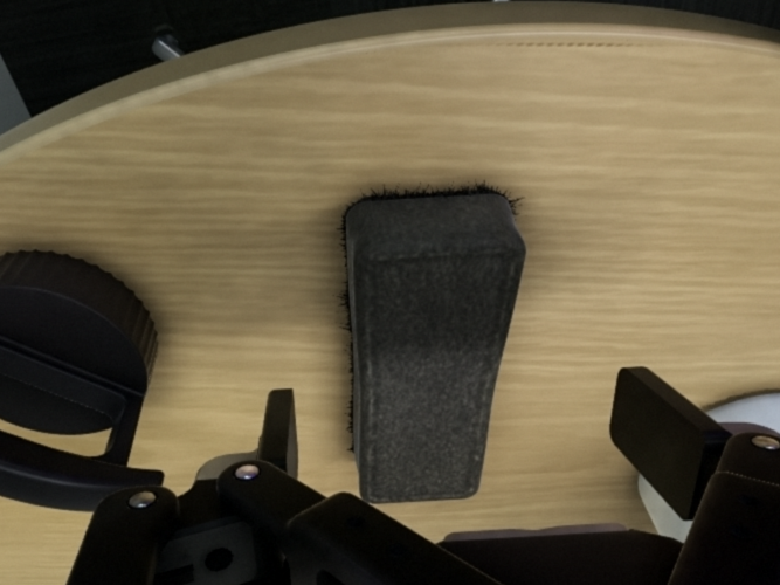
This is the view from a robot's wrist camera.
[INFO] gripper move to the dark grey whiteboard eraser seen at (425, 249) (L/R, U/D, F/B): left: 0.6 cm, up: 3.7 cm, forward: 1.3 cm
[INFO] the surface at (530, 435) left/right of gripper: right
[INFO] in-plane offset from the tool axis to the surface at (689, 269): right: 9.4 cm, up: 2.2 cm
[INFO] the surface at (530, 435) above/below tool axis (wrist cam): down: 6.1 cm
